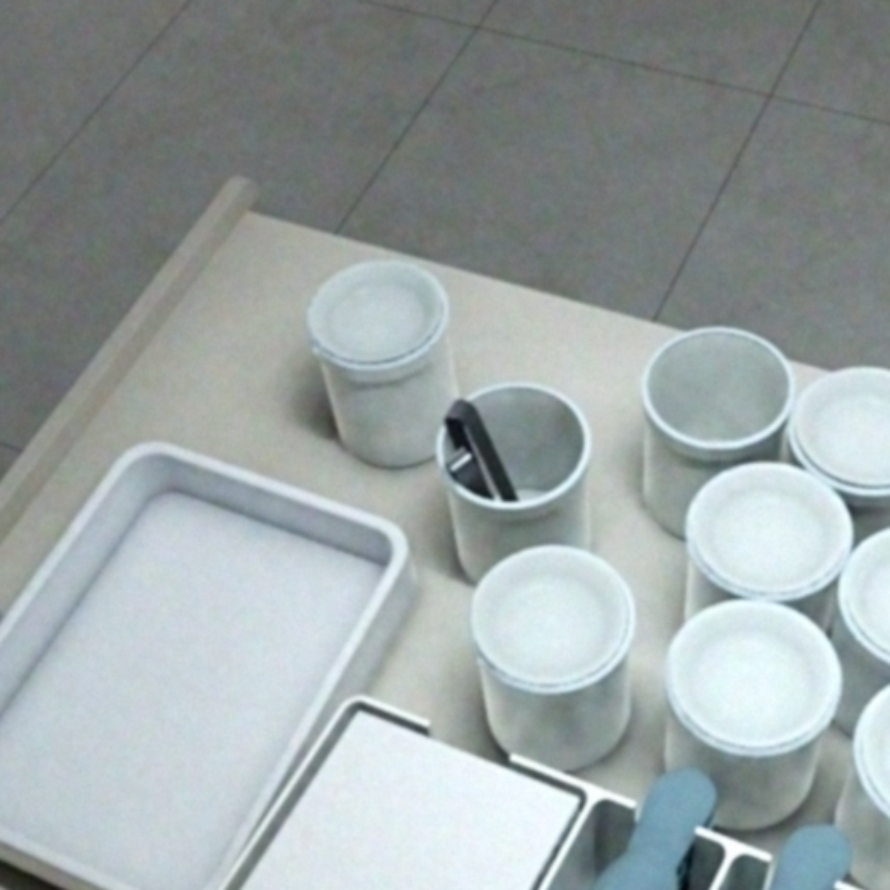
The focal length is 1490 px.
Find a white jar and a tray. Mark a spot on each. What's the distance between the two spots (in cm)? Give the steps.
White jar: pixel (774, 785), depth ~ 93.7 cm
Tray: pixel (123, 793), depth ~ 104.9 cm
Difference in the image plane ~ 43.8 cm
Depth difference = 104.9 - 93.7 = 11.2 cm
Total distance = sqrt(difference in the image plane**2 + depth difference**2) = sqrt(43.8**2 + 11.2**2) = 45.2 cm
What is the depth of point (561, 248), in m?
2.582
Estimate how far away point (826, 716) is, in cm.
89.5
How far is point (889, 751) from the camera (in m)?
0.890
